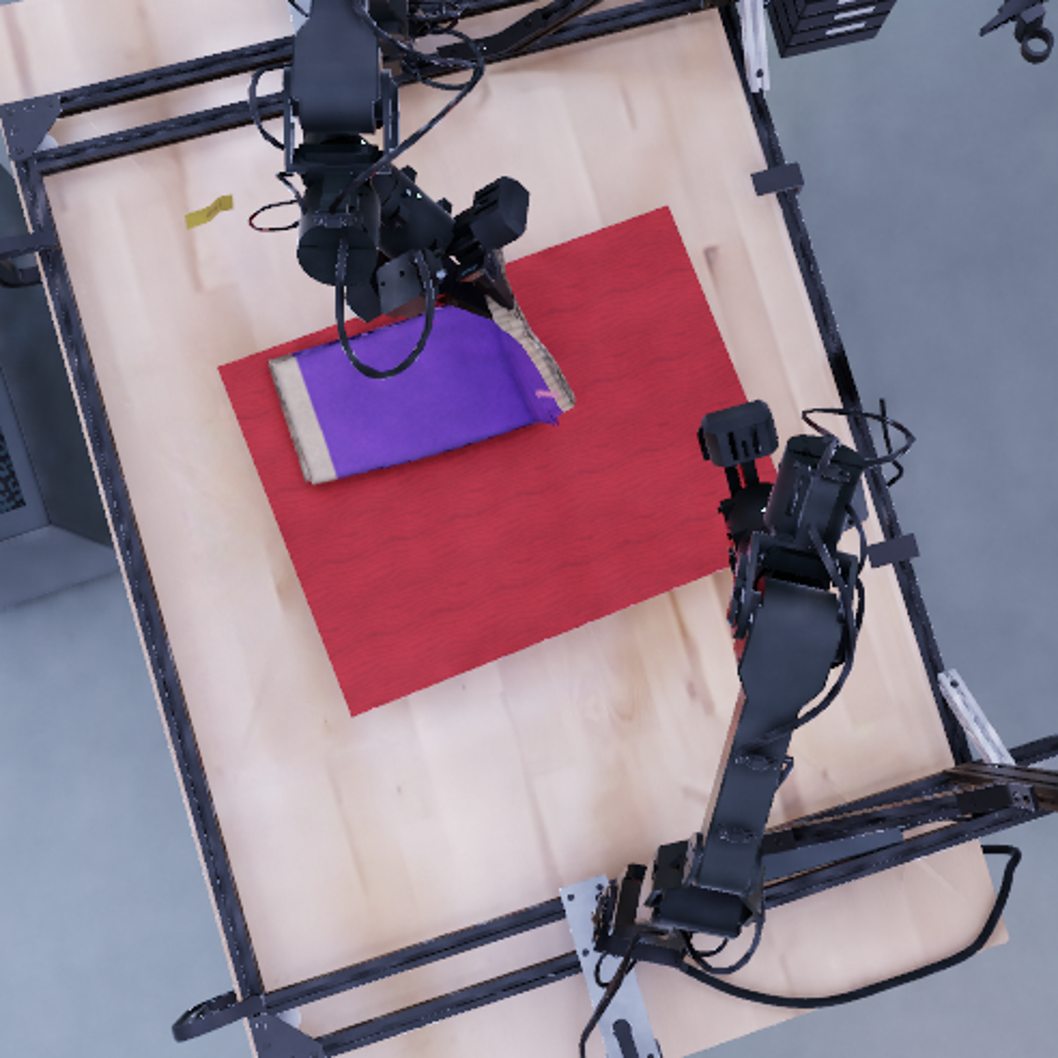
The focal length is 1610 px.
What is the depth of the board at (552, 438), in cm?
156.3
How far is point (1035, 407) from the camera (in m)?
2.587
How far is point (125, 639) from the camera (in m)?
2.378
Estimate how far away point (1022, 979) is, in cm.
247.8
